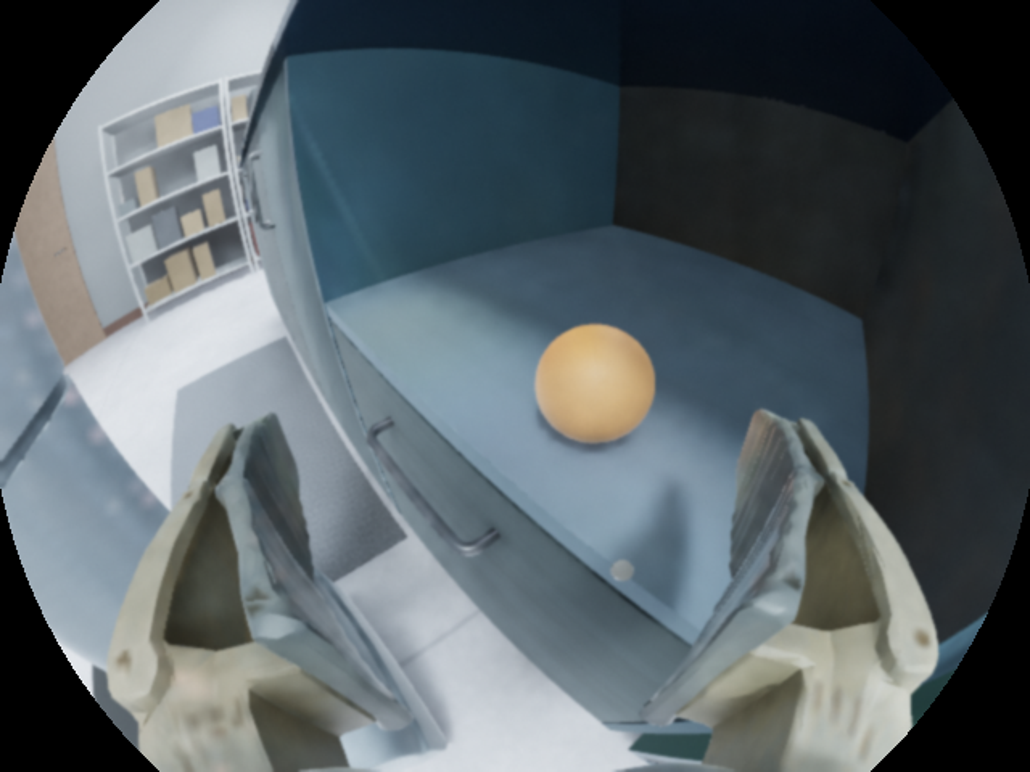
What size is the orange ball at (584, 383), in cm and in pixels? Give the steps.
Physical size ~ 6.3 cm
Endpoints: (536, 383), (655, 383)
Apparent size = 655 - 536 = 119 px
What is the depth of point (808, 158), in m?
0.342
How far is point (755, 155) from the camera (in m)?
0.407
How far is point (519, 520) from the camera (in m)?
0.202
